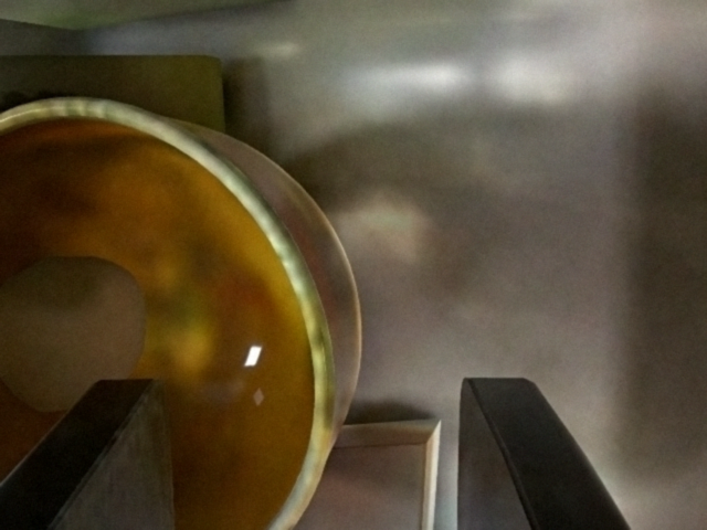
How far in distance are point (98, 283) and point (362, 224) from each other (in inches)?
1.93

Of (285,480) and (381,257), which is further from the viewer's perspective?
(381,257)

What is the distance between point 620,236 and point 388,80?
0.160 ft

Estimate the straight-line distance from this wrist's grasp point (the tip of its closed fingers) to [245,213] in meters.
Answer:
0.06

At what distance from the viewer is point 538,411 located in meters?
0.06

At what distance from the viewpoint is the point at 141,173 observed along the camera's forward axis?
0.12 meters

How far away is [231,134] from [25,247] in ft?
0.14

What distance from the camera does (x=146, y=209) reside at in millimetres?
130

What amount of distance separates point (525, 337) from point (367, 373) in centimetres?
3.2

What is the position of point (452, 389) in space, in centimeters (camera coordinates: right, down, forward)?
(1.9, 2.4, 14.4)

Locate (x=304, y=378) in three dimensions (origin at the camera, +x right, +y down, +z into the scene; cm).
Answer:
(-0.8, 1.8, 12.3)

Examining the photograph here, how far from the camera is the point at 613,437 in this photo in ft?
0.45

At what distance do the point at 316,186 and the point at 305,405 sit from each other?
4.4cm

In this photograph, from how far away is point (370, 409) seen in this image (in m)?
0.15

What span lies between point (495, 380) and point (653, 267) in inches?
2.74

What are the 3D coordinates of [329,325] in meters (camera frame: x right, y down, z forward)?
(-0.003, 0.008, 0.096)

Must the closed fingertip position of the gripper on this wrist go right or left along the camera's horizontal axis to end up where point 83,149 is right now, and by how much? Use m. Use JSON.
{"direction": "left", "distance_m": 0.038}

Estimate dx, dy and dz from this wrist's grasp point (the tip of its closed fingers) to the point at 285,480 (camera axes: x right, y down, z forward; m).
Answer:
(-0.007, 0.011, 0.037)

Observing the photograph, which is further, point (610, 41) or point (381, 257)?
point (381, 257)

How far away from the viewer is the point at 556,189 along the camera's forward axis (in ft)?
0.43

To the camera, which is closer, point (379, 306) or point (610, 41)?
point (610, 41)

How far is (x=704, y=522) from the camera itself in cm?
13.4

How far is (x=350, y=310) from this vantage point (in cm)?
10.9

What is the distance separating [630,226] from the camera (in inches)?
5.03

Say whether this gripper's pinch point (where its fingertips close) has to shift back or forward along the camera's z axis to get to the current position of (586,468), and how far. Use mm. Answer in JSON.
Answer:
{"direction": "back", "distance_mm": 23}
